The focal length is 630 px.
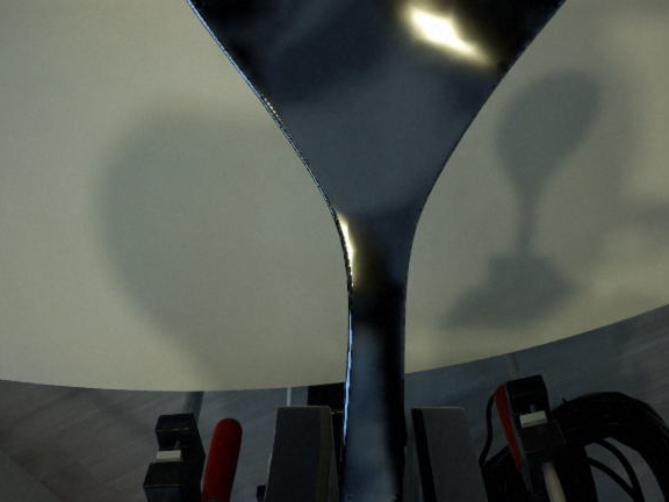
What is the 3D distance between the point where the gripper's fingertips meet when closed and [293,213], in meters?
0.22

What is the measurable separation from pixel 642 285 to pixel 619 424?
0.658 feet

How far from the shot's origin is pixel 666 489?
1.387 ft

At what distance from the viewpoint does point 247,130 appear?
0.28 metres

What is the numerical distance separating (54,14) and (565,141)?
0.723 ft

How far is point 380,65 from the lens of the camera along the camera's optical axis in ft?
0.20

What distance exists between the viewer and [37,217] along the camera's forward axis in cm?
29.9

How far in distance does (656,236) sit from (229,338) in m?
0.22

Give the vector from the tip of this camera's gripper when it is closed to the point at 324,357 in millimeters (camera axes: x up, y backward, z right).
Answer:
(-28, -254, -10)

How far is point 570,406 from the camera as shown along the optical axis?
50.3cm

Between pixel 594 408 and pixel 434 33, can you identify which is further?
pixel 594 408

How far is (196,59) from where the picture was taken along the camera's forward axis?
10.30 inches

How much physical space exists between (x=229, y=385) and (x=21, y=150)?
159mm

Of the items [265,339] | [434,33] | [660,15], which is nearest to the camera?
[434,33]

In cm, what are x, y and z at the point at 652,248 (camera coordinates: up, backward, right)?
(0.1, -30.6, 15.6)

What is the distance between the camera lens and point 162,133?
278 mm

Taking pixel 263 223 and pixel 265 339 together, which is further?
pixel 265 339

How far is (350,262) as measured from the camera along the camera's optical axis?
0.07m

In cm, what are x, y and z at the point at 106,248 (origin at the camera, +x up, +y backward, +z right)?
(0.1, -30.7, -11.0)

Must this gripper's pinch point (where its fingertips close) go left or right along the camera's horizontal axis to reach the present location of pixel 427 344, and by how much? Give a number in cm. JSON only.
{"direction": "right", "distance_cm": 4.5}

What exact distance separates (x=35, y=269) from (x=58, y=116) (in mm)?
82

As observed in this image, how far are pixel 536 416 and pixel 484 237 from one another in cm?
10.5

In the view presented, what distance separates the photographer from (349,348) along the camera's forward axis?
7.1 cm

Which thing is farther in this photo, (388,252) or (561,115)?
(561,115)

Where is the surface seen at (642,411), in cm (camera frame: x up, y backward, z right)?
(-12.2, -47.1, 23.3)

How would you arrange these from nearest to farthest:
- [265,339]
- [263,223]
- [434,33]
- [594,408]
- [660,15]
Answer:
[434,33], [660,15], [263,223], [265,339], [594,408]

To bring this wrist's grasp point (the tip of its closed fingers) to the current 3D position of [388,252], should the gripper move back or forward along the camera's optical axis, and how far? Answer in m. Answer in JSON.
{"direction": "back", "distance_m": 0.020}
